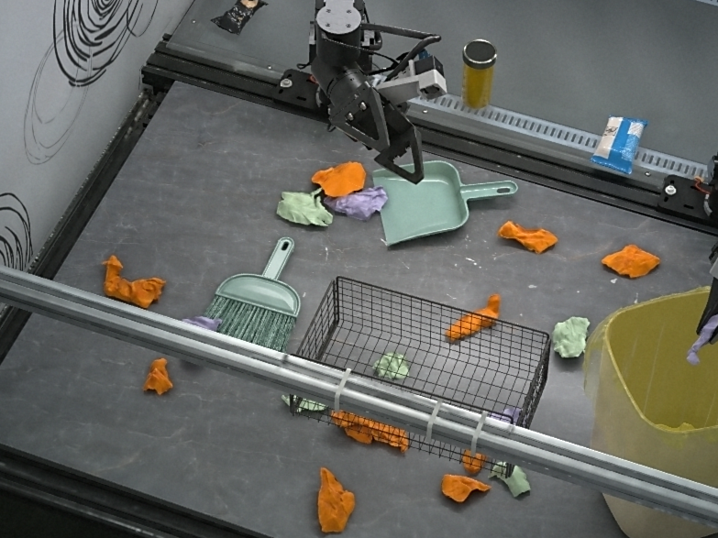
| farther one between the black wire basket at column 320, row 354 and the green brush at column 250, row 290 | the green brush |
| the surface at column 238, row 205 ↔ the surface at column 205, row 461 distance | 45 cm |
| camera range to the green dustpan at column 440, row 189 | 278 cm |
